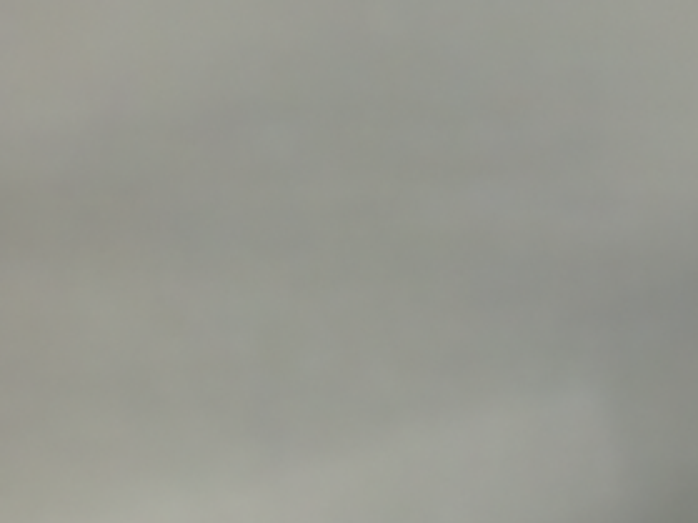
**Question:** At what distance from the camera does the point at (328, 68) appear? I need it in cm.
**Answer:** 19.6 centimetres.

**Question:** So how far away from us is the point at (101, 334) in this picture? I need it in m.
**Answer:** Around 0.195 metres.

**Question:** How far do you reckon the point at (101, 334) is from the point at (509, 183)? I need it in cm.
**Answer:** Roughly 4.6 centimetres in a straight line.

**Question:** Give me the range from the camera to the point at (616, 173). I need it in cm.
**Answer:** 19.2 centimetres or so.

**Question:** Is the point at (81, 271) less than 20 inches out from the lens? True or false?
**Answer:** true

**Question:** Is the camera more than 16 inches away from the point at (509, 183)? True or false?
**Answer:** false

